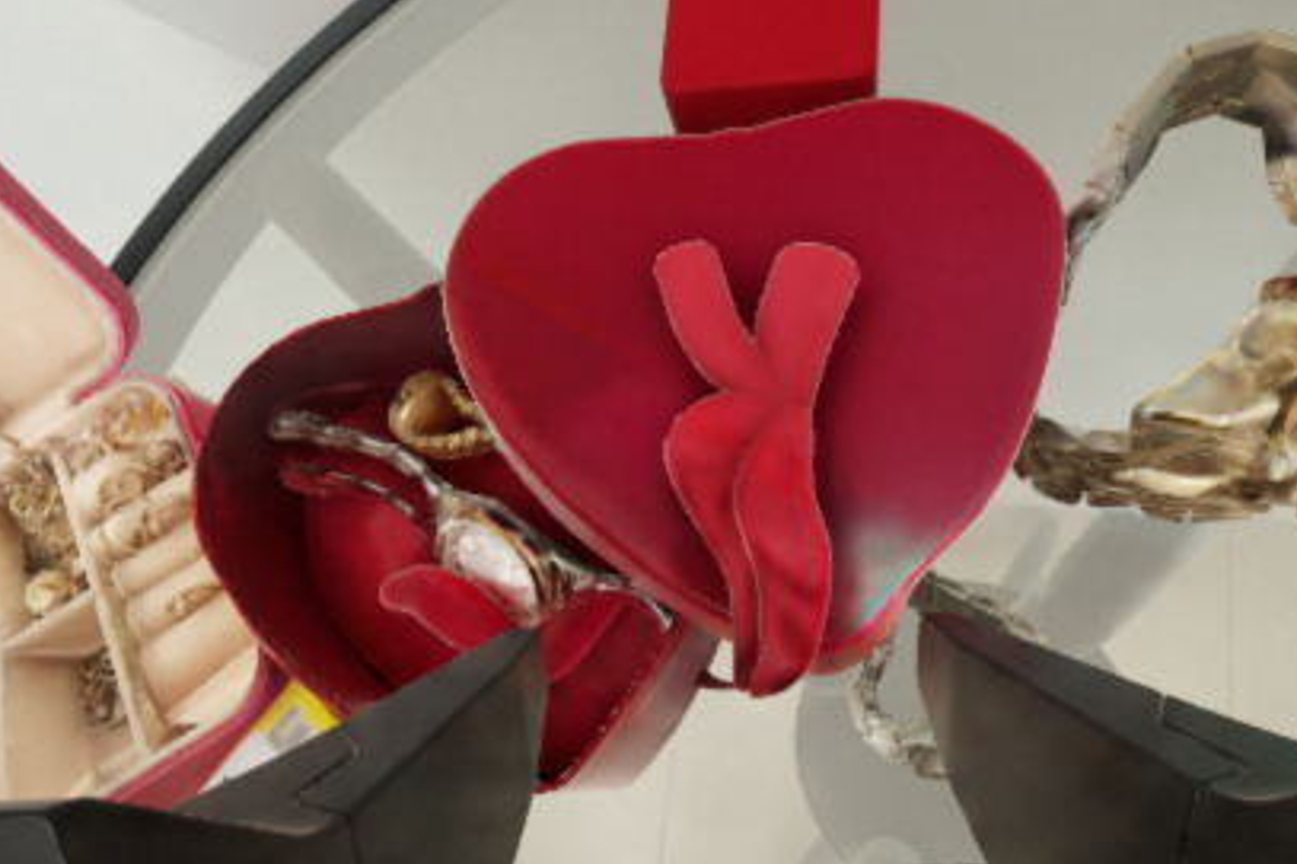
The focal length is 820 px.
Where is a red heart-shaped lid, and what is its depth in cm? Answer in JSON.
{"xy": [807, 406], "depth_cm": 15.1}
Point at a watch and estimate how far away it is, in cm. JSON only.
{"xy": [463, 524], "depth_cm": 19.0}
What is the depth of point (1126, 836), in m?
0.065
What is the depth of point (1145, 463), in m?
0.168
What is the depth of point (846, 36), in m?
0.188
